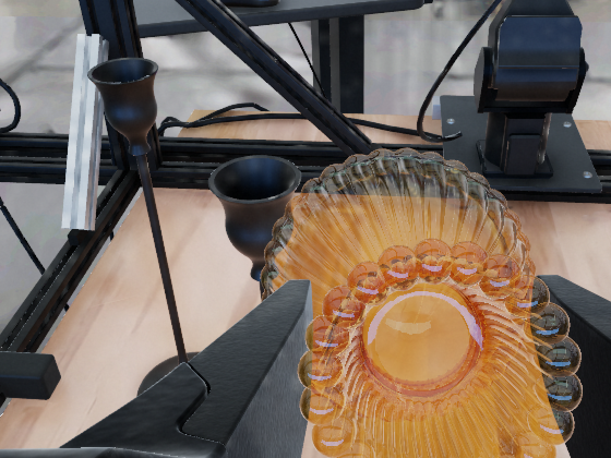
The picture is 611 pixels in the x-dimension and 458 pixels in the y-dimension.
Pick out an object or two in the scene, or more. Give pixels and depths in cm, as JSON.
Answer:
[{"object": "amber glass container", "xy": [428, 385], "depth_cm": 11.3}]

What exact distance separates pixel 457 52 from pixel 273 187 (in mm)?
339

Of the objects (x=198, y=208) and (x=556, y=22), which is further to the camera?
(x=198, y=208)

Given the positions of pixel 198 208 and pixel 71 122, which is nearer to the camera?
pixel 71 122

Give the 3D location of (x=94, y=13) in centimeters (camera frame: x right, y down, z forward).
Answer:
(-18.1, -18.5, 59.6)

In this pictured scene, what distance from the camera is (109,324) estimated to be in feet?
1.731

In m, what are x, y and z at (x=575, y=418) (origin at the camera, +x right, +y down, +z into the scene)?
(0.037, 0.026, 0.093)

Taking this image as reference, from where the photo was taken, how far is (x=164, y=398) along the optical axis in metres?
0.072

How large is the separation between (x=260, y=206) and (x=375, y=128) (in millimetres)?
555

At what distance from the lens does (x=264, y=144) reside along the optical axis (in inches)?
28.26

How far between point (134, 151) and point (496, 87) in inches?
12.92

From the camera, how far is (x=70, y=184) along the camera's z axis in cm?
57.7

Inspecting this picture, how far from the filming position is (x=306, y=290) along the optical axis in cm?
10.5

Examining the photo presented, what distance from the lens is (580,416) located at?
0.091 meters

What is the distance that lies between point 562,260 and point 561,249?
1.6 cm

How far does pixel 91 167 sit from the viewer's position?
0.580 meters

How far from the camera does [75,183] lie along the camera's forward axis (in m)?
0.582

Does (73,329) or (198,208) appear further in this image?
(198,208)
